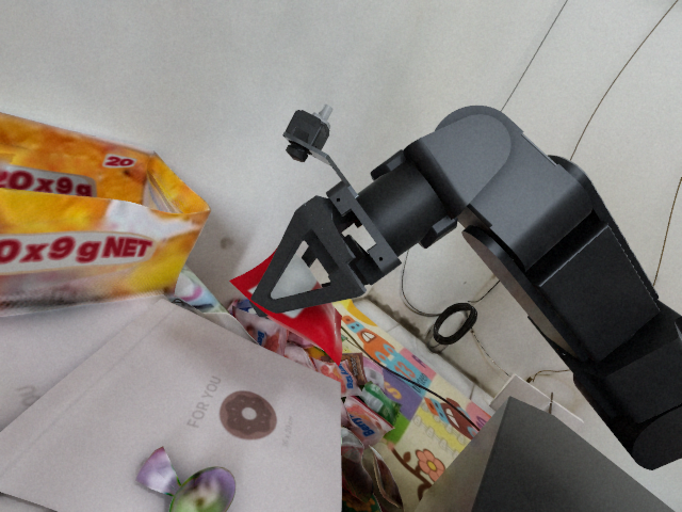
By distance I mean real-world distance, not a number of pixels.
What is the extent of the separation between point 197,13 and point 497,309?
1063 millimetres

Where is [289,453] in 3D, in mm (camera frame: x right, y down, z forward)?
(-34, 131, 228)

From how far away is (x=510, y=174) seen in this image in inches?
8.63

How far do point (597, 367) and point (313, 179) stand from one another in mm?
453

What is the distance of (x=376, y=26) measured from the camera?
48.7cm

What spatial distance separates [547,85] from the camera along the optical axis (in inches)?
40.02

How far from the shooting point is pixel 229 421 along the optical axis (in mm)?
224

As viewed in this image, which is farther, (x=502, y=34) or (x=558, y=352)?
(x=502, y=34)

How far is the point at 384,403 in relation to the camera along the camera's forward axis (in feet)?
2.226

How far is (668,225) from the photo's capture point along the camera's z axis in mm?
879

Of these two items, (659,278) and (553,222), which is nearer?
(553,222)

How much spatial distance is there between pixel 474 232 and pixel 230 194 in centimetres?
32.7

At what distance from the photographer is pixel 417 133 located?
0.802 metres

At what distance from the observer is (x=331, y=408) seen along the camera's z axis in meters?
0.291

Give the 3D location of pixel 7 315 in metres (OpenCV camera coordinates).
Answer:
(-0.204, 0.036, 0.210)

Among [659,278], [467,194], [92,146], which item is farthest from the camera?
[659,278]

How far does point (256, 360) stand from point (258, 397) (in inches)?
1.62
